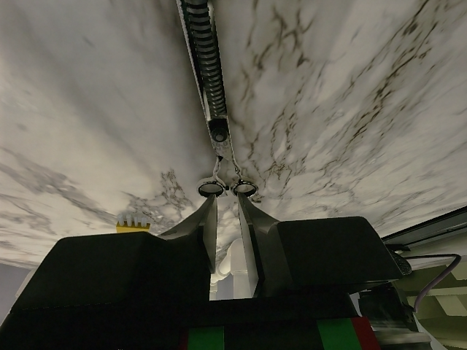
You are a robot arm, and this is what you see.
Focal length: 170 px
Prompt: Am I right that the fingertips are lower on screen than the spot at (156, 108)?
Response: Yes.

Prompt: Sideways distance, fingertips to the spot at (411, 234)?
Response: Roughly 35.5 centimeters right for the spot at (411, 234).

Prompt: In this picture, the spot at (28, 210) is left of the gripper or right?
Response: Left, judging by the image.

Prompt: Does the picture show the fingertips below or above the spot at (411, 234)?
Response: The fingertips appear above the spot at (411, 234) in the picture.

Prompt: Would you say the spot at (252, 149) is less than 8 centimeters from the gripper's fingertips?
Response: Yes

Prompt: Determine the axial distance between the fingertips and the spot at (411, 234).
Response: 2.2 centimeters or so.

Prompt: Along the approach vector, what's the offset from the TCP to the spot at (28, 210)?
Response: I'd say 0.8 centimeters.

